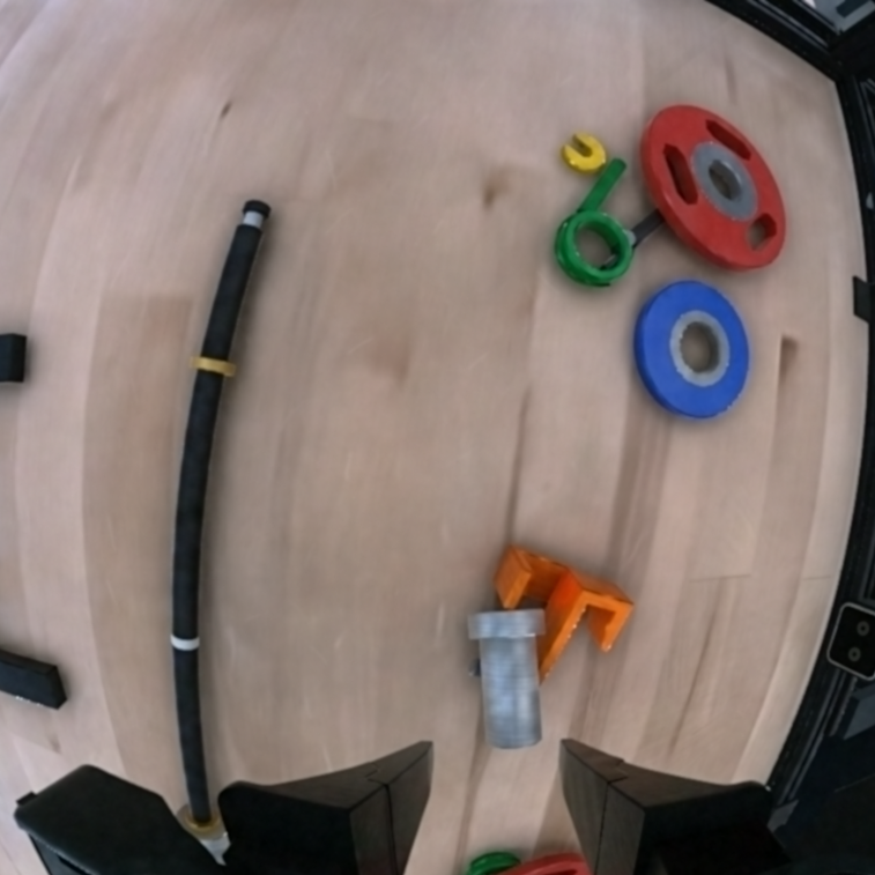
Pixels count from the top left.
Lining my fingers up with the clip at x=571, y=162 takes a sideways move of 3.4 centimeters to the right.
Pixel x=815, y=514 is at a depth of 23.3 centimeters.
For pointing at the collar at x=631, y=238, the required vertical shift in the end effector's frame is up.
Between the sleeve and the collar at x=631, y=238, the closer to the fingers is the sleeve.
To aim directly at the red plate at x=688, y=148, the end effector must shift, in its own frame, up.
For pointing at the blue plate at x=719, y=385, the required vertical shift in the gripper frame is up.
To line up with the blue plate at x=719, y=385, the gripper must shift right.
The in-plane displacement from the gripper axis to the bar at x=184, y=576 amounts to 11.8 centimeters to the left and 5.1 centimeters up.
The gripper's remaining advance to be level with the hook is 3.1 centimeters.
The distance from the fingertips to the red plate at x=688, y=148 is 26.7 centimeters.
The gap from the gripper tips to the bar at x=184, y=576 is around 12.9 centimeters.
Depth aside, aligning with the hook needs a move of 1.0 centimeters to the right and 5.4 centimeters up.
